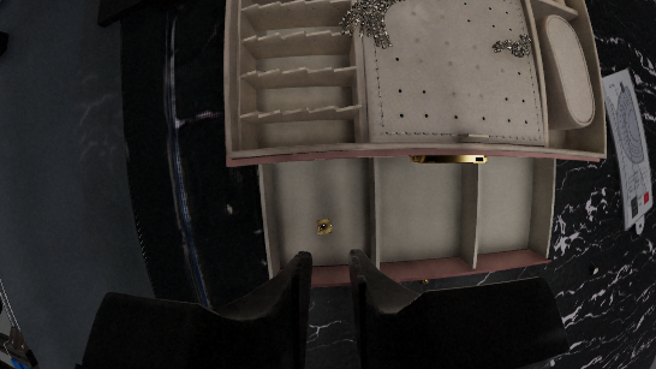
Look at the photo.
Question: Is the fingertip distance to the cream oval cushion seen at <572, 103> shorter than 7 cm? Reply YES or NO.
Answer: NO.

Question: My fingers vs the silver jewelry seen at <385, 1>: how far apart, left to right?
Answer: Just about 2.9 cm to the right.

Question: Should the TCP slide left or right to align with the rhinestone jewelry seen at <362, 27>?
Answer: Right, as far as I can tell.

Question: Still short of the silver jewelry seen at <385, 1> after the jaws advance 4 cm straight ahead? Reply YES or NO.
Answer: YES.

